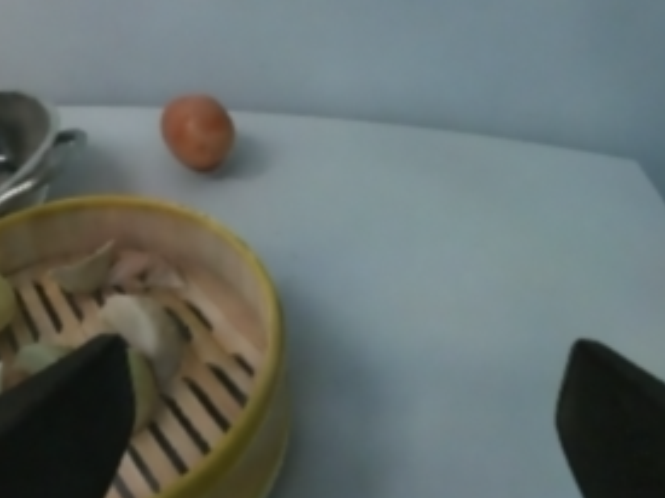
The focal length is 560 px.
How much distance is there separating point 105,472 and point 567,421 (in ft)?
0.33

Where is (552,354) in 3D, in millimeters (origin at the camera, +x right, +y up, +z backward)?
(137, -65, -324)

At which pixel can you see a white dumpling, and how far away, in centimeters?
[158, 346], 25.6 centimeters

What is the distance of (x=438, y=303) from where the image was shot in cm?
35.6

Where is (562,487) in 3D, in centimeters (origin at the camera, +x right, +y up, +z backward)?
(11.6, -12.1, -24.9)

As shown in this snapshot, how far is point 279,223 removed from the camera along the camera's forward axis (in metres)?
0.42

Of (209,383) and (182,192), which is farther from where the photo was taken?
(182,192)

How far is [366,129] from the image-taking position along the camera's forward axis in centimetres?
55.9

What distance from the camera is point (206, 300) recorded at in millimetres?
306

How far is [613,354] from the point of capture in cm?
10.3

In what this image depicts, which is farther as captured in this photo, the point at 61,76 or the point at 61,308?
the point at 61,76

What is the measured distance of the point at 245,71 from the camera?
0.56 metres

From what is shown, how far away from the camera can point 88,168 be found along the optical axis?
1.553ft

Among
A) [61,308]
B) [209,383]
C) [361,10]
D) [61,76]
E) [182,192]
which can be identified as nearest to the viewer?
[209,383]

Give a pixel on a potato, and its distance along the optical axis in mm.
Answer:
[204, 143], 433 mm

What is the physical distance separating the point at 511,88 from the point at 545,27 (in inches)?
2.90

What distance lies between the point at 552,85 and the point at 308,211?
11.77 inches

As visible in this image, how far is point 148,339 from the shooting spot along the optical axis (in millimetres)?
255

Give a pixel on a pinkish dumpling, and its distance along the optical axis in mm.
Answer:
(143, 267), 310 mm

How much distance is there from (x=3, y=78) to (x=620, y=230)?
686 mm
